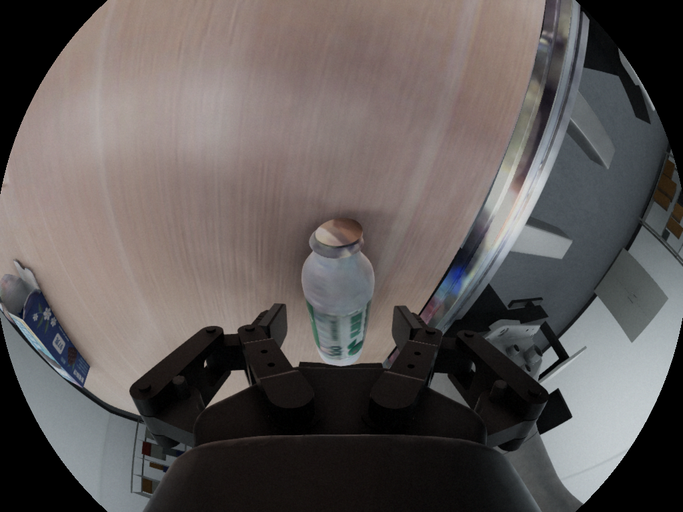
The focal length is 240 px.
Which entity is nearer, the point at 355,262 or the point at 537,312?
the point at 355,262

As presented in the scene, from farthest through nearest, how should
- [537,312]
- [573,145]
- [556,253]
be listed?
[573,145] > [537,312] > [556,253]

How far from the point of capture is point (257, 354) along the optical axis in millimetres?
74

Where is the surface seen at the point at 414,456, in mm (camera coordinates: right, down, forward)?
(8, 23, 20)

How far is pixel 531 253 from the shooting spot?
0.609 ft

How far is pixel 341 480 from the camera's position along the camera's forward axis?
1.6cm

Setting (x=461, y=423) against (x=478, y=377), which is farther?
(x=478, y=377)

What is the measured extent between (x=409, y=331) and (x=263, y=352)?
71 mm

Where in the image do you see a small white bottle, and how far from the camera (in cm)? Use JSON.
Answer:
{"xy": [335, 312], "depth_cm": 12.3}

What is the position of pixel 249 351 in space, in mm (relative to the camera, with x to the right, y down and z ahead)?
(-33, 34, 76)

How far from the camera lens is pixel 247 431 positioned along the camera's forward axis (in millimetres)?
46

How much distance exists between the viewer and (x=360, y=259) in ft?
0.395

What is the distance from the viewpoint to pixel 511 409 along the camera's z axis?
5.3cm

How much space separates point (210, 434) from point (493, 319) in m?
0.294

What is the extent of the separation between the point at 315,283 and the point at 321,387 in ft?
0.193

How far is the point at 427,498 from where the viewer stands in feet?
0.045

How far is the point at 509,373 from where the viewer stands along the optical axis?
6.4 centimetres

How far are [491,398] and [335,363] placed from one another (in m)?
0.126
